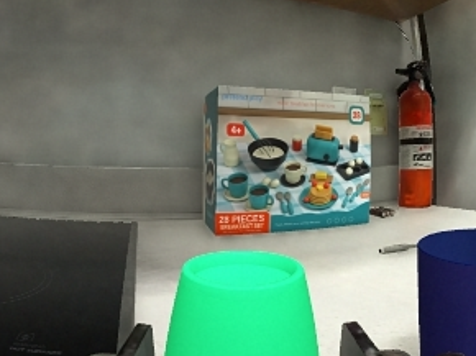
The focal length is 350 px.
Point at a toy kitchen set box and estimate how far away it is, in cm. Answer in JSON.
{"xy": [288, 182], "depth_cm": 55.5}
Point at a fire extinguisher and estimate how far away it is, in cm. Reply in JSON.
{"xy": [411, 128], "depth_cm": 74.1}
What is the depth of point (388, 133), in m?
0.837
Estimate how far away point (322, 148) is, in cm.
57.4
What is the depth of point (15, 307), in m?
0.199
